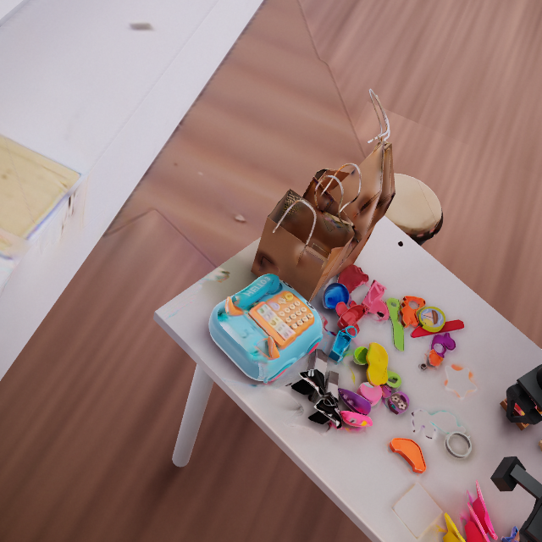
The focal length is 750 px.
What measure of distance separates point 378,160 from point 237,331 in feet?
1.17

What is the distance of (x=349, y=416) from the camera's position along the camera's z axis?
1164 mm

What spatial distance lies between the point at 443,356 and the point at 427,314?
8.2cm

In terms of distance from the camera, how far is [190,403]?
149.0 cm

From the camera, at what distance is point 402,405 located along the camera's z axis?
3.964ft

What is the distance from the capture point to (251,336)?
113.9 centimetres

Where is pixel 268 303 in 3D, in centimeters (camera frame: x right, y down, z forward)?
(-0.3, 5.1, 118.3)

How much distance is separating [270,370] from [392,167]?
14.94 inches

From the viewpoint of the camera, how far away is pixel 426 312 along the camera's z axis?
133.0 cm

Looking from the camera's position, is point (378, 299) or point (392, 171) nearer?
point (392, 171)

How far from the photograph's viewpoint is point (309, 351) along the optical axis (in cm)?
121.2

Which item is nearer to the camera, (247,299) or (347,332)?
(247,299)

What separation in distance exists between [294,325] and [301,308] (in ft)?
0.13

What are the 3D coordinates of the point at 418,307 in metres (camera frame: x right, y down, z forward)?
(0.260, 0.065, 1.330)

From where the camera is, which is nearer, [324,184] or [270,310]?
[270,310]

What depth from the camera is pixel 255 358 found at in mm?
1134

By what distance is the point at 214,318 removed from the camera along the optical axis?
1.16 meters
